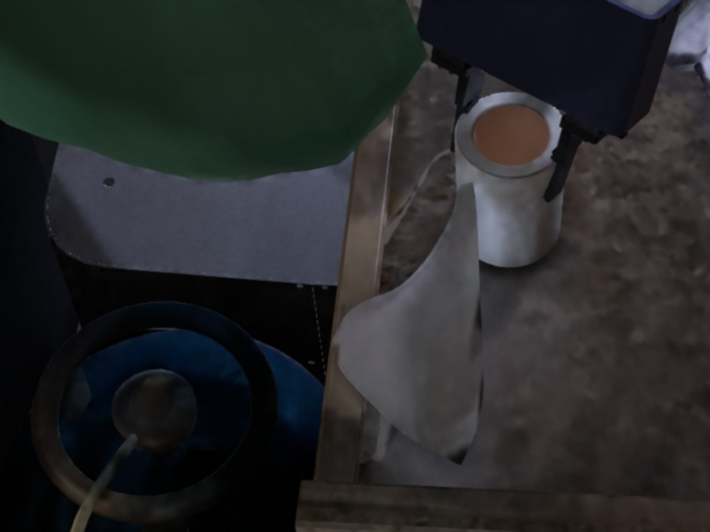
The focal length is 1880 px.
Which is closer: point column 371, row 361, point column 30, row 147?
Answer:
Point column 371, row 361.
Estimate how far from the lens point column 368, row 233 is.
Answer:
49.1 in.
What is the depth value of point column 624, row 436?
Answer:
46.3 in.
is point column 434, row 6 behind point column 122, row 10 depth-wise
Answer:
Yes.
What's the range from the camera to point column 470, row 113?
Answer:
46.8 in.
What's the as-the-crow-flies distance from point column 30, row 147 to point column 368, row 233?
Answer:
33.3 in.
